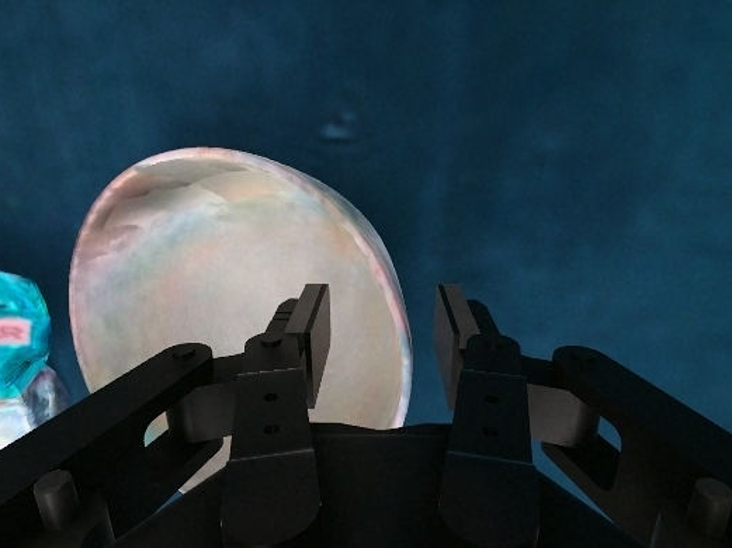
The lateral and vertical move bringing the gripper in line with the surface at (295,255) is 3 centimetres left and 1 centimetre up.
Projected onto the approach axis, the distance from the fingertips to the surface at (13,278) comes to 6 centimetres.
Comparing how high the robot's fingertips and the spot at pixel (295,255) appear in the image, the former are lower.
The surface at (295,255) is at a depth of 19 centimetres.
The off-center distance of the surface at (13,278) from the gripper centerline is 16 centimetres left.
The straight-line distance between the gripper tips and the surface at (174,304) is 9 centimetres.
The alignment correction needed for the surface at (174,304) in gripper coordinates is 8 centimetres left and 1 centimetre down.
